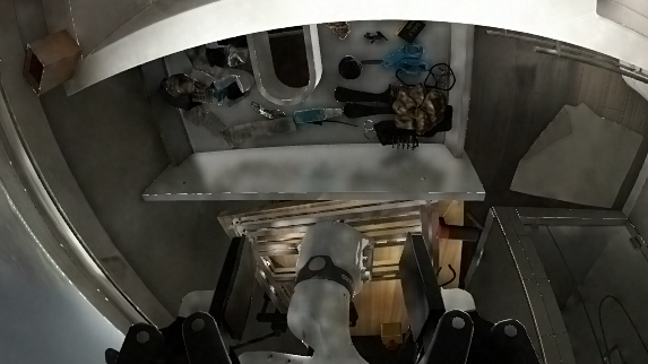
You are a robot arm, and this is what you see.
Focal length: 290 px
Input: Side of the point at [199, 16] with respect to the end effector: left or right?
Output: Left.
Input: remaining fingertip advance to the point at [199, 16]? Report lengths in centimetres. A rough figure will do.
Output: The point at [199, 16] is 27 cm ahead.
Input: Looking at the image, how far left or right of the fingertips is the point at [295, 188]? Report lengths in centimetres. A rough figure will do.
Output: About 6 cm to the left, I think.
